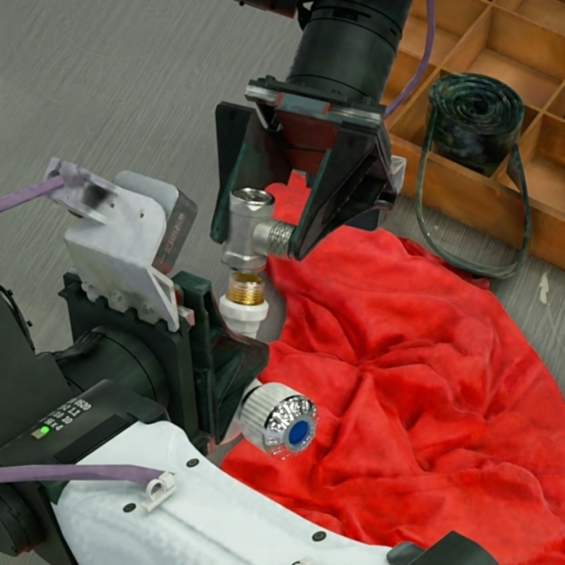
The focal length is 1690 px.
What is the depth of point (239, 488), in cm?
67.8
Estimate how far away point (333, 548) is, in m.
0.628
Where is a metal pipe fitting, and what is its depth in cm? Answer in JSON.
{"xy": [246, 207], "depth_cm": 92.8}
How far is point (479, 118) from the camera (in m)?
1.219
